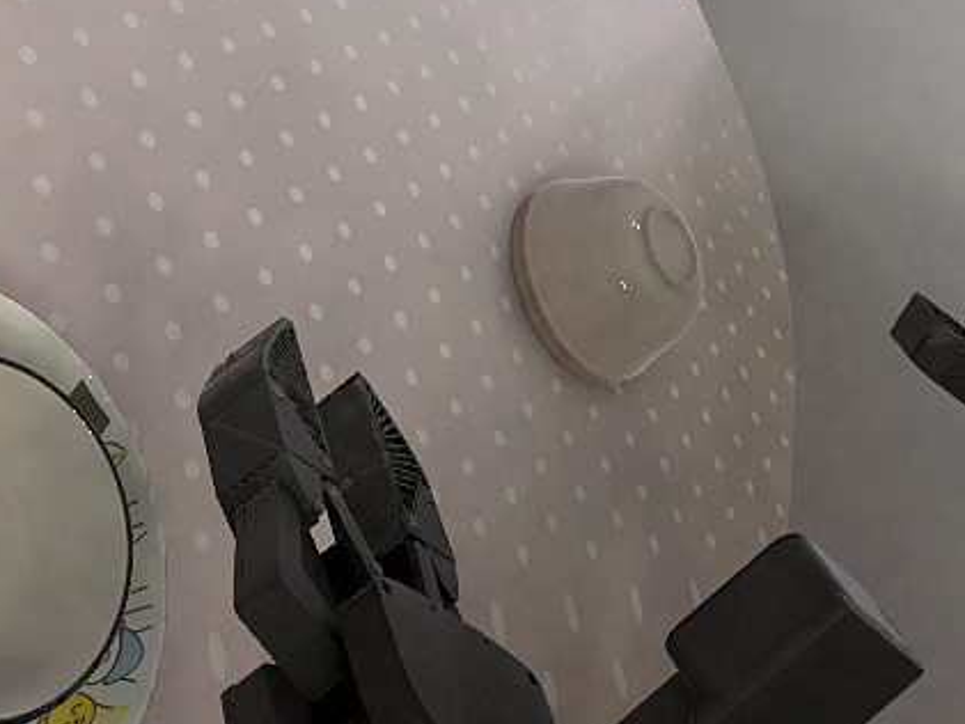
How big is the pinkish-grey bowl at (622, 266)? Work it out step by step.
Actual size ≈ 11.4 cm
Edges: (570, 181), (657, 356)
Size in pixels = sqrt((657 - 570)^2 + (356 - 181)^2) = 195 px
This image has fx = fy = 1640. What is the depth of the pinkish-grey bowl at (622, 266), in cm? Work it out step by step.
Depth = focal length * actual size / size in pixels = 1640 * 11.4 / 195 = 95.9 cm
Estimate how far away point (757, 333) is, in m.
1.143
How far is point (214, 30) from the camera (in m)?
0.828
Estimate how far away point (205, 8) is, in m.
0.829
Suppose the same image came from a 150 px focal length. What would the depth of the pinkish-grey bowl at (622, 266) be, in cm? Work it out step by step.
Depth = focal length * actual size / size in pixels = 150 * 11.4 / 195 = 8.8 cm
